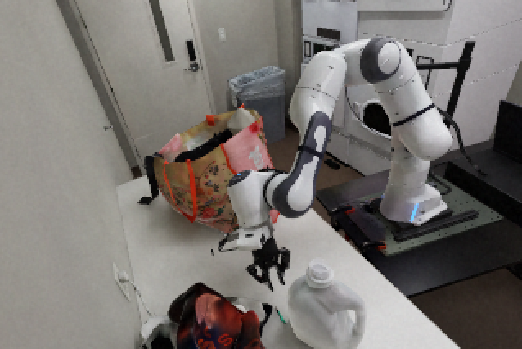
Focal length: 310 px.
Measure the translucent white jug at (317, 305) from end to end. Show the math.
Physical size ≈ 21.9 cm
Edges: (292, 282), (358, 343)
Size in the image = √((358 − 292)² + (343 − 282)²) = 90 px
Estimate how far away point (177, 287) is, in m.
1.081
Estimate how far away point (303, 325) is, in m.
0.766
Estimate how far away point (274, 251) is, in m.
0.835
